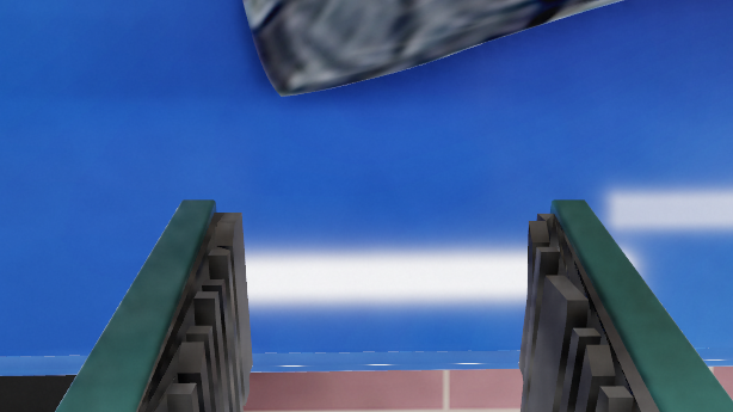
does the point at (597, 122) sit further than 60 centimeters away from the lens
No.
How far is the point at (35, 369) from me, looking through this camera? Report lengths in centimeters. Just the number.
25.8
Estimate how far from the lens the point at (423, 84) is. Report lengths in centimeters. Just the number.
24.1
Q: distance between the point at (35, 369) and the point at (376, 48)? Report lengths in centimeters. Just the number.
16.0
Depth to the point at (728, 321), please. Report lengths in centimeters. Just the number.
25.5
